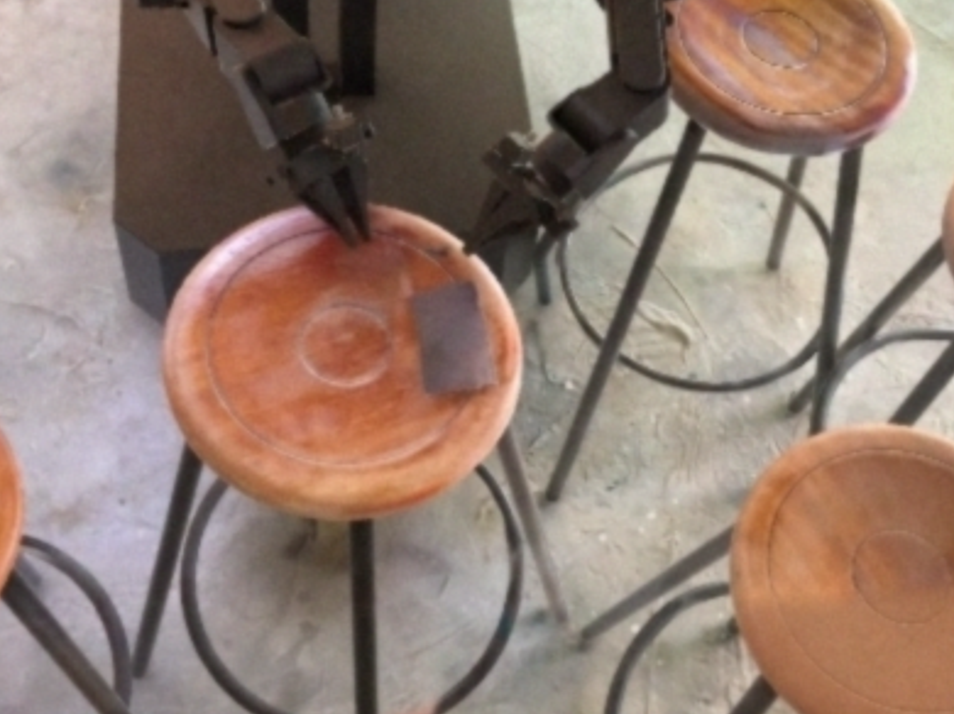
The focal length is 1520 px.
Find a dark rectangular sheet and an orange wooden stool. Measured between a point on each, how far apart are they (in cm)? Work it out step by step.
Dark rectangular sheet: at (458, 368), depth ≈ 142.4 cm
Orange wooden stool: at (255, 343), depth ≈ 141.7 cm
Difference across the image ≈ 19.0 cm
Depth difference = 142.4 - 141.7 = 0.7 cm
Total distance = √(difference across the image² + depth difference²) = √(19.0² + 0.7²) = 19.0 cm
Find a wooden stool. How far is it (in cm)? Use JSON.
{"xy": [930, 558], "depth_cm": 135.7}
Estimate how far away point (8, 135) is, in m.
2.479
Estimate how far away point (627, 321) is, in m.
1.915
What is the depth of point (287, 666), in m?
2.000
